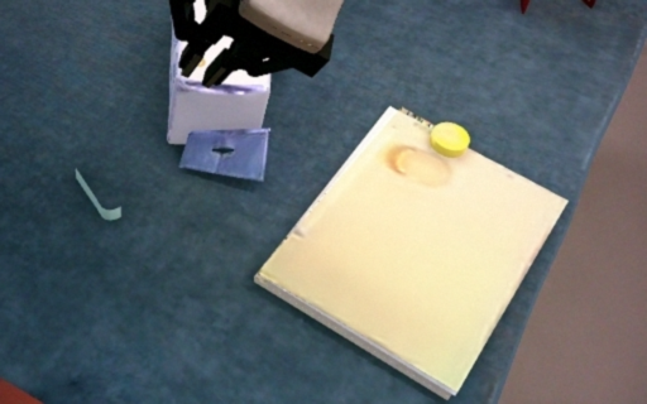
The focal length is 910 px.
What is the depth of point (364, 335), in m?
0.841
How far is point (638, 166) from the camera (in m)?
2.118
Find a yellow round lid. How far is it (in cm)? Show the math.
Pixel: (458, 138)
Edges: (432, 131), (467, 148)
Size in the image = √((467 − 432)² + (148 − 131)²) = 39 px
Actual size ≈ 4.3 cm
Depth = focal length × actual size ÷ size in the image = 910 × 4.3 ÷ 39 = 100.3 cm
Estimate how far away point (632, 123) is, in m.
2.204
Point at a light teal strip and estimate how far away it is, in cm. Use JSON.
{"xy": [109, 213], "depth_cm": 89.2}
